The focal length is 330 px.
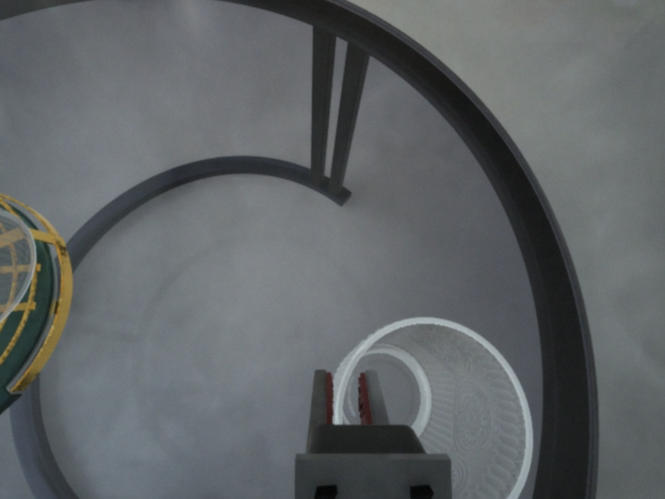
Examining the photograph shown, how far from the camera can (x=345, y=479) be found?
56mm

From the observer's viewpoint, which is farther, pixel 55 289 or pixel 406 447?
pixel 55 289

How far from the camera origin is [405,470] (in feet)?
0.186

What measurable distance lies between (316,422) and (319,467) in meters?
0.070

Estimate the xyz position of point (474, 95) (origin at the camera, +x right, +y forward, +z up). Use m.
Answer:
(0.149, 0.350, 0.161)

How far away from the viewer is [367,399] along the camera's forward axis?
133mm

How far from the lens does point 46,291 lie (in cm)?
25.2

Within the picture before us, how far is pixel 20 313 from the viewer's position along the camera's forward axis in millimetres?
246

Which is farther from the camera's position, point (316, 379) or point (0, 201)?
point (0, 201)

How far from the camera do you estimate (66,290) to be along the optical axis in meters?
0.248

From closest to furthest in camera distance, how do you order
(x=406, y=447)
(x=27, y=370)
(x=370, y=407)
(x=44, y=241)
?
(x=406, y=447) < (x=370, y=407) < (x=27, y=370) < (x=44, y=241)

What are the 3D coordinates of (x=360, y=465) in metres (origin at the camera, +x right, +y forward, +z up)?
(0.005, 0.057, -0.037)

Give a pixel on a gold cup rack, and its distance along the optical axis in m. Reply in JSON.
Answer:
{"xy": [46, 351], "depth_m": 0.234}

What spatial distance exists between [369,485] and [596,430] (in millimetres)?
292

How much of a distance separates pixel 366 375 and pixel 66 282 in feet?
0.804

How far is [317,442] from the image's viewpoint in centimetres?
6.6

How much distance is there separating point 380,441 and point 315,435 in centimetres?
1.4

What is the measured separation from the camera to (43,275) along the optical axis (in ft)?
0.839
